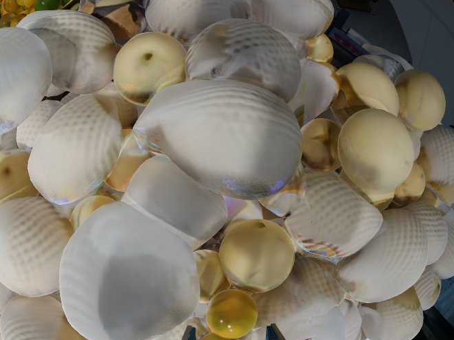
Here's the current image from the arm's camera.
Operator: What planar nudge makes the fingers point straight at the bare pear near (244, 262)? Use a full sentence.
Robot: In the wrist camera view, aligning the jaws with the bare pear near (244, 262) takes a move of 12 millimeters to the right and 56 millimeters up.
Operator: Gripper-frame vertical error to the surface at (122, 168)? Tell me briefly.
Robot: Move the gripper 137 millimeters up.
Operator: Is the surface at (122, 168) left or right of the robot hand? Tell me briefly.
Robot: Measured against the claw, the surface at (122, 168) lies left.
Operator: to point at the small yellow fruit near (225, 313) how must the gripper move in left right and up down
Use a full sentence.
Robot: Pointing the fingers straight at the small yellow fruit near (225, 313) calls for a shift of 4 millimeters to the left and 12 millimeters up.
